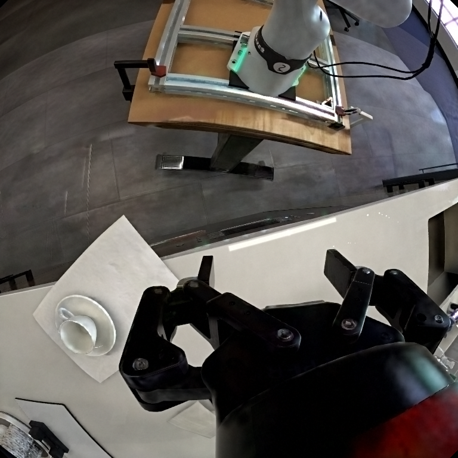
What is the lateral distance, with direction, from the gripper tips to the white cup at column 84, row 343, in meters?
Left: 0.271 metres
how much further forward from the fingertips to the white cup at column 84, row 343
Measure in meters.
~0.055 metres
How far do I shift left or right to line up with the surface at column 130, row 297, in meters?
Left: 0.187 metres
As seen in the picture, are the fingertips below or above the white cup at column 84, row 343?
Above
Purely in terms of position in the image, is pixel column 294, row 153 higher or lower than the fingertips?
Higher
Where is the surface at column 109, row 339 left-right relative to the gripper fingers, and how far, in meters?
Left: 0.231 metres
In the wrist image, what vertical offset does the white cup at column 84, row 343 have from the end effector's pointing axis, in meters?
Down: 0.192 metres
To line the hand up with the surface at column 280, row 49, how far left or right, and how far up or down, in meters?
Right: 0.067 metres, up: 0.295 metres
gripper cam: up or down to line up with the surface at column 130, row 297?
Down
